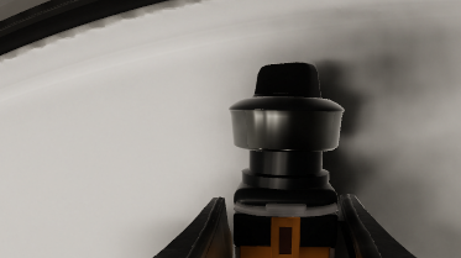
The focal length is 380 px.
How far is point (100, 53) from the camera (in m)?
0.122
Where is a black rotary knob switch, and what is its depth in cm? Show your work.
Pixel: (291, 256)
Edge pixels: (235, 192), (336, 192)
Span in pixels = 336 - 235 = 101 px
Actual span ≈ 2.7 cm
Depth = focal length * actual span / span in pixels = 380 * 2.7 / 101 = 10.2 cm
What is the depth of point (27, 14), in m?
0.123
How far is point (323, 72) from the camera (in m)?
0.124
